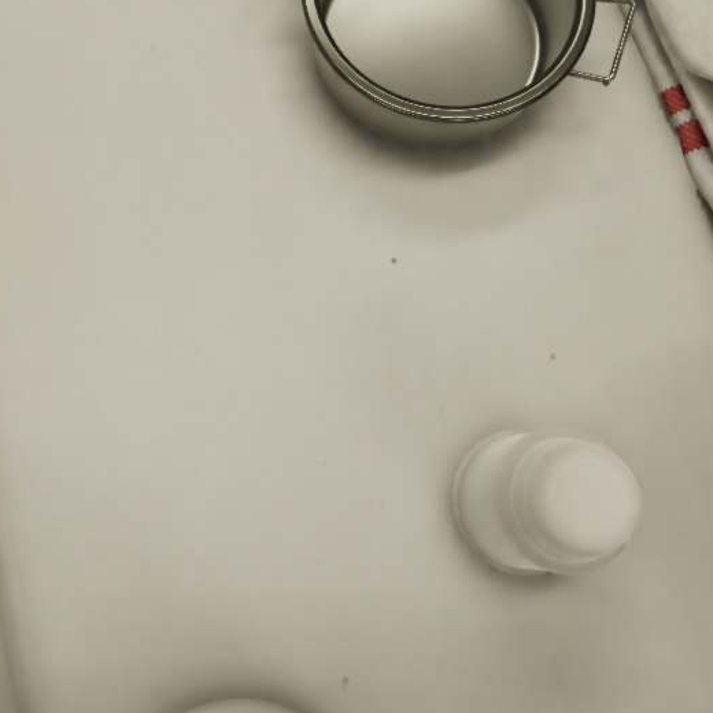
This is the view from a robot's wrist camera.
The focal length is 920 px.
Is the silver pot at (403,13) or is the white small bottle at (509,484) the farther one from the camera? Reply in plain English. Between the white small bottle at (509,484) and the silver pot at (403,13), the one that lies farther from the camera is the silver pot.
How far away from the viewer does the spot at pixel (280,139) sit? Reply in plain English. The estimated depth of the spot at pixel (280,139) from the camera is 33.0 centimeters.
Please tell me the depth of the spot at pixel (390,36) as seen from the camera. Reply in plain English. The spot at pixel (390,36) appears at a camera distance of 33.9 centimeters.
